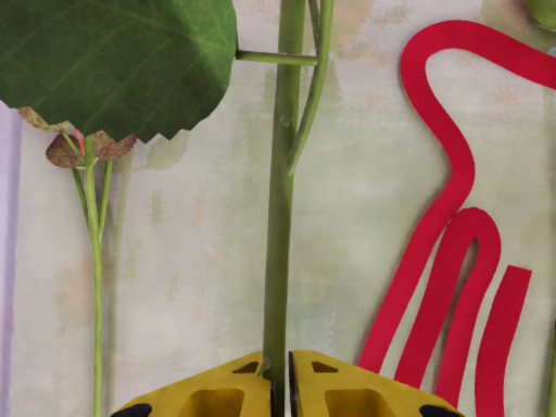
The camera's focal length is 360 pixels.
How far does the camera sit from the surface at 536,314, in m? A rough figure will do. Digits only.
0.17
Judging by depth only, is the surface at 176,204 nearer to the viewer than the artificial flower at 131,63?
No
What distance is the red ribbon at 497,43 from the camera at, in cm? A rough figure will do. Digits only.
16
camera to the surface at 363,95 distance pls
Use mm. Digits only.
167
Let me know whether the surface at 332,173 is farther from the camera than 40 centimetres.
No
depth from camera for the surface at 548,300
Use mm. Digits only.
165
